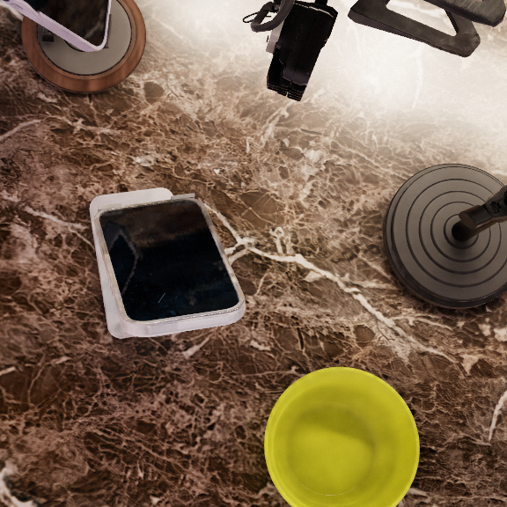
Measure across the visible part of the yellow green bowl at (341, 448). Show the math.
Actual size ≈ 11.3 cm
Opposite edges: (264, 437), (418, 437)
Apparent size = 418 - 264 = 154 px
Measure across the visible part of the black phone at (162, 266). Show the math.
Actual size ≈ 7.9 cm
Opposite edges: (108, 281), (224, 251)
Apparent size = √((224 - 108)² + (281 - 251)²) = 120 px
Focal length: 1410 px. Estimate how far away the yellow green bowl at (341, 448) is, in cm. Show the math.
Depth = focal length · actual size / apparent size = 1410 · 11.3 / 154 = 103.5 cm
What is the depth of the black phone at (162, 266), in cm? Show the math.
Depth = focal length · actual size / apparent size = 1410 · 7.9 / 120 = 92.8 cm
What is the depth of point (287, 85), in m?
0.814
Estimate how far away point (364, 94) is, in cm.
112.2
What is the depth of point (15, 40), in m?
1.084
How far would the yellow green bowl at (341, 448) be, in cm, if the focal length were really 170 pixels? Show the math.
Depth = focal length · actual size / apparent size = 170 · 11.3 / 154 = 12.5 cm
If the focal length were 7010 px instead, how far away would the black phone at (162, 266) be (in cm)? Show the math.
Depth = focal length · actual size / apparent size = 7010 · 7.9 / 120 = 461.5 cm
